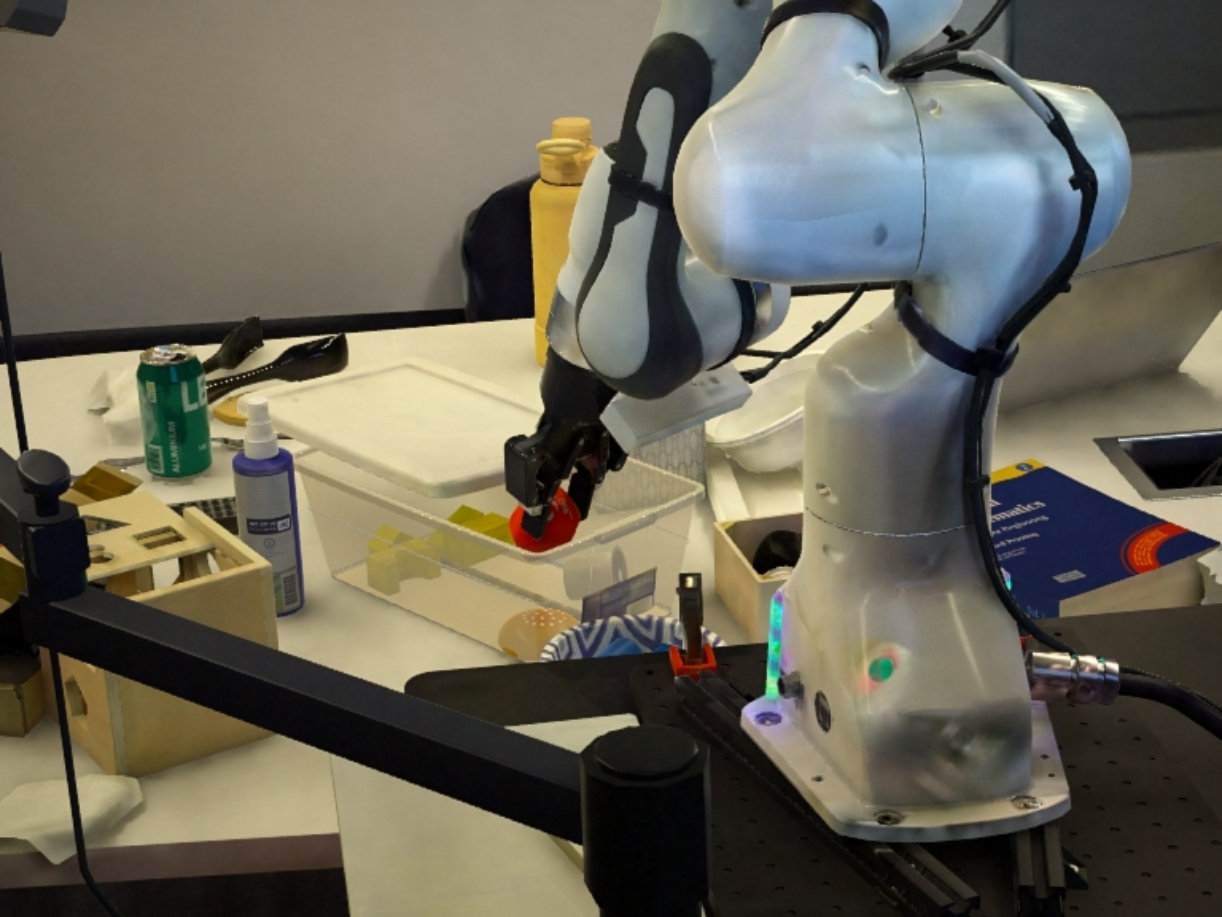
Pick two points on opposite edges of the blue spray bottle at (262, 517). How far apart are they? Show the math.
True size ≈ 5.0 cm
Edge pixels: (237, 520), (297, 515)
Size in pixels = √((297 − 237)² + (520 − 515)²) = 60 px
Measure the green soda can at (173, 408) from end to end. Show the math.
True size ≈ 13.1 cm
Edge pixels: (167, 345), (181, 480)
Size in pixels = √((181 − 167)² + (480 − 345)²) = 136 px
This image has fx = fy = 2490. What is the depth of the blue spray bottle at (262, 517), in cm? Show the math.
Distance from the camera = focal length × true size / size in pixels = 2490 × 5.0 / 60 = 207.5 cm
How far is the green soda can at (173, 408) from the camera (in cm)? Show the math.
Distance from the camera = focal length × true size / size in pixels = 2490 × 13.1 / 136 = 239.8 cm
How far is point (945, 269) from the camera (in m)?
1.37
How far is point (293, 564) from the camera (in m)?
2.10
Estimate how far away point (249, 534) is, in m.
2.08
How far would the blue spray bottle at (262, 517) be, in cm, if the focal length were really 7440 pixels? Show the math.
Distance from the camera = focal length × true size / size in pixels = 7440 × 5.0 / 60 = 620.0 cm
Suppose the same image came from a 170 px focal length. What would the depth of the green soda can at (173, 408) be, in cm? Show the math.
Distance from the camera = focal length × true size / size in pixels = 170 × 13.1 / 136 = 16.4 cm
